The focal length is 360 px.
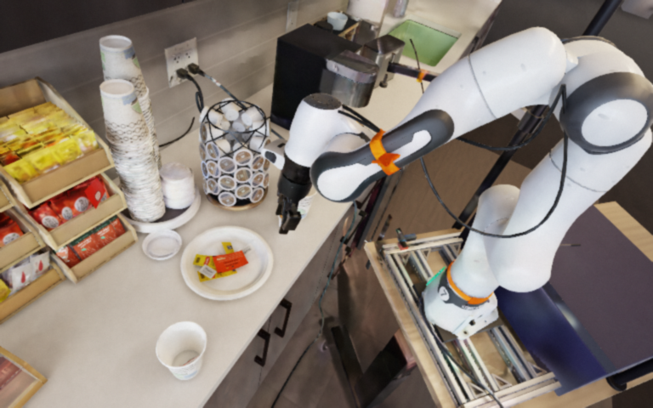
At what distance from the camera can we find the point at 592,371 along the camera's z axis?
0.832 meters

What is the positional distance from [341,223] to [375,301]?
2.595ft

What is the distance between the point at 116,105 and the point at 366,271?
63.11 inches

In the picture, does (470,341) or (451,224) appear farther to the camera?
(451,224)

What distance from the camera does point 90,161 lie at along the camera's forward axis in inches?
27.45

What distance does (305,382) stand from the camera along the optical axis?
1.590 m

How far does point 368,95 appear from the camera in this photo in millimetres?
1185

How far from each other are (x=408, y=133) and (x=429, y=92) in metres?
0.076

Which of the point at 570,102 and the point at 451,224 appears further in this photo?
the point at 451,224

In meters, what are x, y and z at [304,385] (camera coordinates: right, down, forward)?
(-0.095, 0.799, 1.580)

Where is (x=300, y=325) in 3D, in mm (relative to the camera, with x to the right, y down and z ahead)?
(-127, 599, 1762)

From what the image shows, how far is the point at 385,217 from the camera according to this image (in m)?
2.386

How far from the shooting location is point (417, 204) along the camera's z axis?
2532 mm

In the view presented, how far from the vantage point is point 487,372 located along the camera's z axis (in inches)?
35.51

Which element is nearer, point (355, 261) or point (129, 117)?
point (129, 117)

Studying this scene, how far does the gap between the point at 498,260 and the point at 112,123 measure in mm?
815

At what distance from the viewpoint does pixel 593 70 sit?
47.5cm
